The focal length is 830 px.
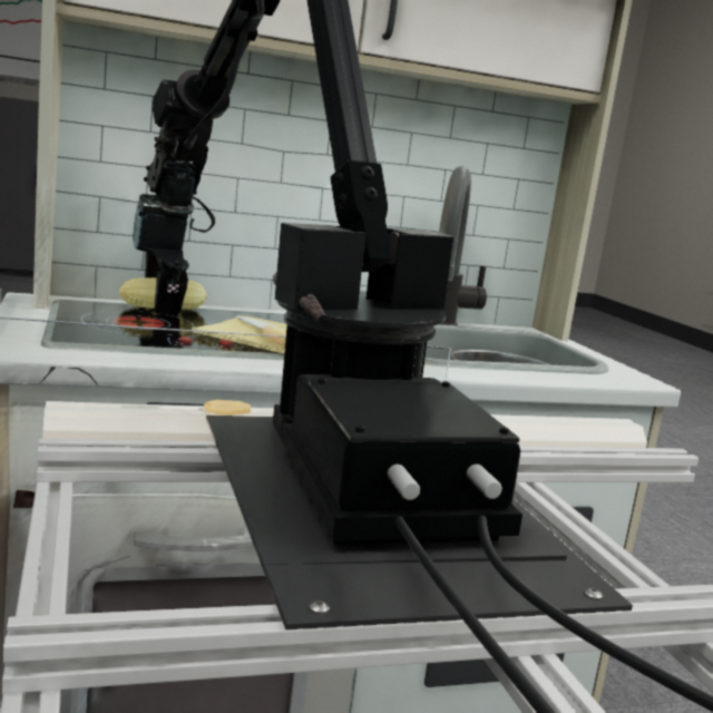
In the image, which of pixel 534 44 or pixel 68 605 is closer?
pixel 68 605

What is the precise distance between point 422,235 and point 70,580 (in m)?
0.439

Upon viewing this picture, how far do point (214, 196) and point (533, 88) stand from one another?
1.247 feet

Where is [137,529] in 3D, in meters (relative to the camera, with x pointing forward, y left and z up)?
(0.719, 0.189, -0.149)

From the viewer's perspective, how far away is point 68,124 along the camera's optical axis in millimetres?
871

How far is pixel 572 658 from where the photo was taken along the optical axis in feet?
2.974

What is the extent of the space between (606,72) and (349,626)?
816 mm

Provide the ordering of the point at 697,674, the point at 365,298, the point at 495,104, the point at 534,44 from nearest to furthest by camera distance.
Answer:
the point at 697,674, the point at 365,298, the point at 534,44, the point at 495,104

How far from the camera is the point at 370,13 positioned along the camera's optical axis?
87.0 cm

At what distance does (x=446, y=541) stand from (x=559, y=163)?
74.5cm

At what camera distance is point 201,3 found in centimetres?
82.0

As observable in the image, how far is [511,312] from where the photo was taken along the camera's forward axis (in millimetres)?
1081

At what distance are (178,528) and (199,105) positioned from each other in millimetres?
372

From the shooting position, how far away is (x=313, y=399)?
1.473 feet

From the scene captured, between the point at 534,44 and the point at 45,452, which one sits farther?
the point at 534,44

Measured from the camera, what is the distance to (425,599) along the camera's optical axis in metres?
0.360

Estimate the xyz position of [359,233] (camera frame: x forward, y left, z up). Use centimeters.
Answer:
(49.1, -0.2, 7.2)

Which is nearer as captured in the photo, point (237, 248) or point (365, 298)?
point (365, 298)

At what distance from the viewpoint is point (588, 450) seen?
0.605 m

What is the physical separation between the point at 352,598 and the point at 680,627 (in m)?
0.165

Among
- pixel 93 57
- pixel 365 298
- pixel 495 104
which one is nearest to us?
pixel 365 298

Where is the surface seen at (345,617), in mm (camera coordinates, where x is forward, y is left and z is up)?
(338, 4, -106)

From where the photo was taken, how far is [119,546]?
0.718 m
